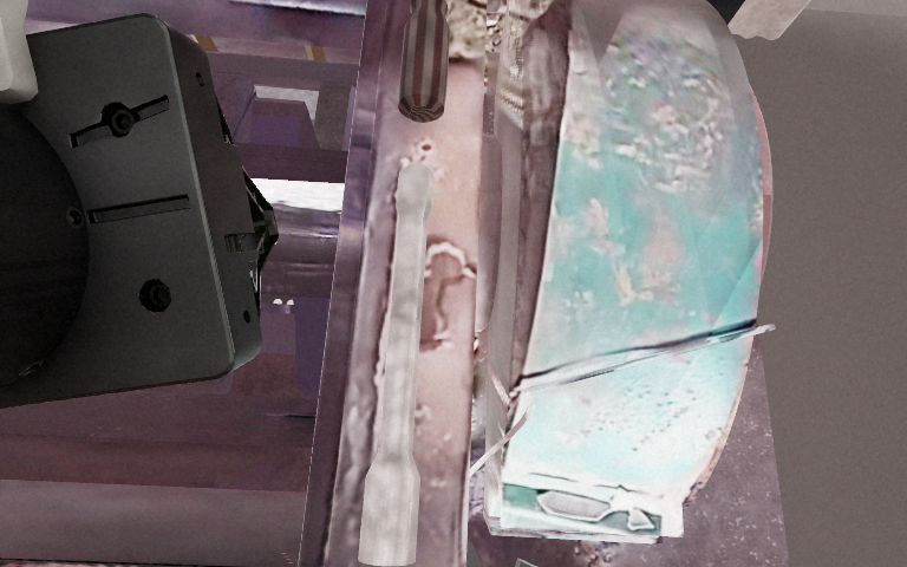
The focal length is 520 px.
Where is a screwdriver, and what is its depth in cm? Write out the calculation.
Location: (426, 41)
Opposite edges: (401, 59), (448, 62)
Apparent size = √((448 − 401)² + (62 − 59)²) = 47 px
True size ≈ 2.0 cm
Depth = focal length × true size / apparent size = 520 × 2.0 / 47 = 22.1 cm
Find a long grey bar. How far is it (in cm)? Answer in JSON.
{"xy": [397, 490], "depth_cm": 17.1}
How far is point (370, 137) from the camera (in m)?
0.229
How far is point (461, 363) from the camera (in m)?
0.205
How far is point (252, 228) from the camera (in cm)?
10.8
